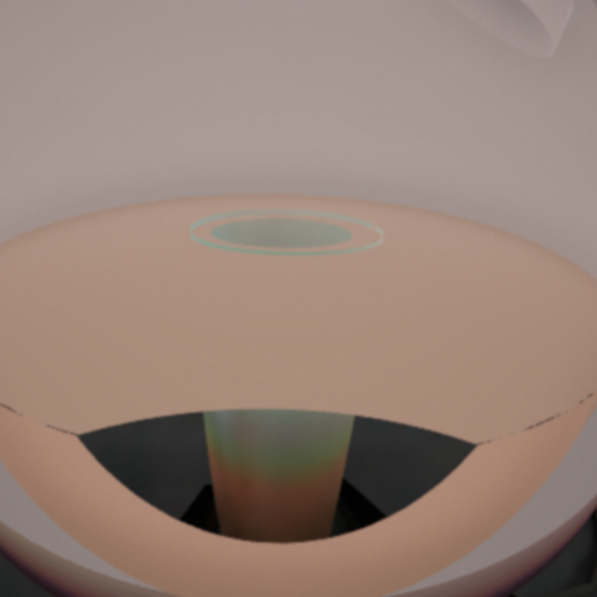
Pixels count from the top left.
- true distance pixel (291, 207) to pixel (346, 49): 3.4 cm.
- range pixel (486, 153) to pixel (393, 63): 2.5 cm.
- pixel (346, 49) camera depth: 7.0 cm.
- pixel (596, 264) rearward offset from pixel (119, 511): 3.1 cm.
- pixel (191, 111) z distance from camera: 7.8 cm.
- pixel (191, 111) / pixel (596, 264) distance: 7.8 cm.
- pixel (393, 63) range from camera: 6.9 cm.
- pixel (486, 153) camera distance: 6.7 cm.
